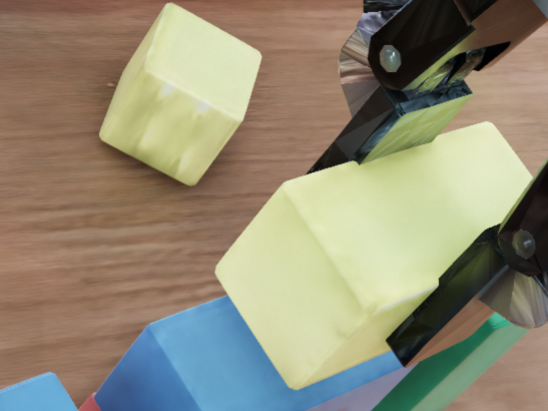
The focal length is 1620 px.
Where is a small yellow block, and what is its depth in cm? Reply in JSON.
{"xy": [179, 79], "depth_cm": 40.7}
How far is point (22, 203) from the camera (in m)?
0.40
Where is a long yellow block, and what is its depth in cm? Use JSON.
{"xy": [396, 237], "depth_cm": 29.1}
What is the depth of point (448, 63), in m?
0.29
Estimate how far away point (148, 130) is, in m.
0.42
